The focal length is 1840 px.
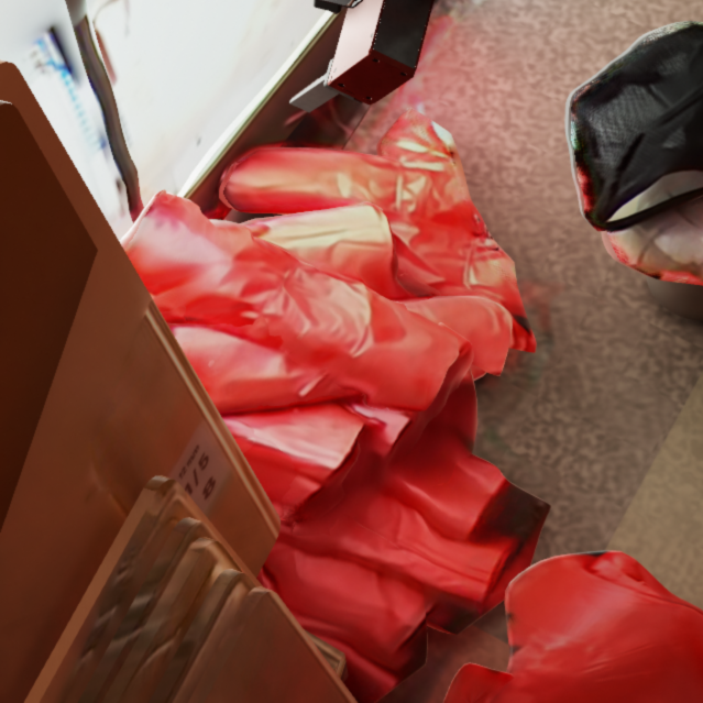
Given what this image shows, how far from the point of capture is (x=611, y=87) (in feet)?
5.655

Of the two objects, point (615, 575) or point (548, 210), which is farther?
point (548, 210)

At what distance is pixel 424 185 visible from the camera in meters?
2.047

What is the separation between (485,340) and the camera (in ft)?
6.294

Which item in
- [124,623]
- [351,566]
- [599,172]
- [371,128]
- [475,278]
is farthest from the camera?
[371,128]

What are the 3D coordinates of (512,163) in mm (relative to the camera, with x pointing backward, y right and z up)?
(-2154, 188, 220)

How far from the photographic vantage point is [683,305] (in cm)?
202.5

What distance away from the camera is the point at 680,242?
1.720 m

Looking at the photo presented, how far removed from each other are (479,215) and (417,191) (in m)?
0.073

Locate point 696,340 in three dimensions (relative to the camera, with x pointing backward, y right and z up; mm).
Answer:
(-2053, 386, 12)

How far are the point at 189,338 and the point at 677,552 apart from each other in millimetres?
564

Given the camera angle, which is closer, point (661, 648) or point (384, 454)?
point (661, 648)

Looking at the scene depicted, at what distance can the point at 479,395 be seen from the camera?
2.037 m

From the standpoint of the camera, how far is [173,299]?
188.3 centimetres

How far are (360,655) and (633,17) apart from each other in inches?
34.34

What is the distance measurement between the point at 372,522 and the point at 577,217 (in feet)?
1.548

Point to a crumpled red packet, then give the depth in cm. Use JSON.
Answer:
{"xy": [175, 239], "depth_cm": 187.2}

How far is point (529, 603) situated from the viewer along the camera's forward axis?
4.906ft
